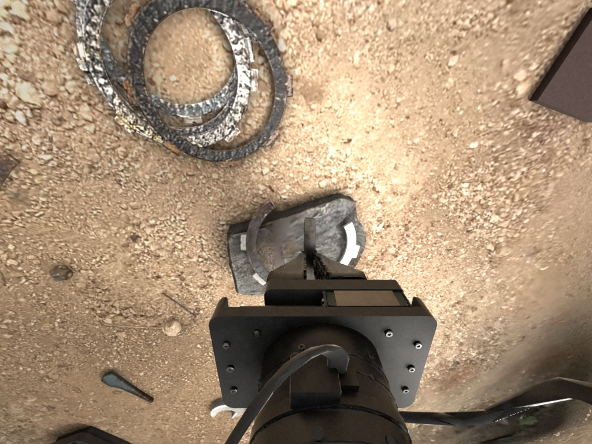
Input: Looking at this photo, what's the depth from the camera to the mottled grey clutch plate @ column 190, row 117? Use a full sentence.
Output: Measured from the camera, the mottled grey clutch plate @ column 190, row 117 is 7.6 inches away.
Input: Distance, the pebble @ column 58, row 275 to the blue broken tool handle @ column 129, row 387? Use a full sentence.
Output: A string stretched from the pebble @ column 58, row 275 to the blue broken tool handle @ column 129, row 387 would measure 8.0 inches.
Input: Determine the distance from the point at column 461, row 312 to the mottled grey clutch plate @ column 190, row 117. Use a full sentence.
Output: A straight line from the point at column 461, row 312 to the mottled grey clutch plate @ column 190, row 117 would be 17.0 inches long.
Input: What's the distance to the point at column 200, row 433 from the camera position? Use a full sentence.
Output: Along the camera's viewing axis, the point at column 200, row 433 is 16.6 inches out.
